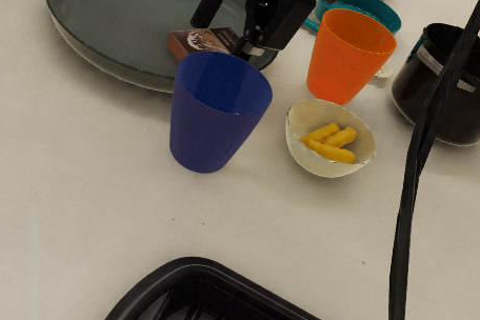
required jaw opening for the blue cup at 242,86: 7 cm
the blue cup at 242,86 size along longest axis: 10 cm
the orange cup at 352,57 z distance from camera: 55 cm
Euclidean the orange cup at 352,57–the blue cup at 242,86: 13 cm
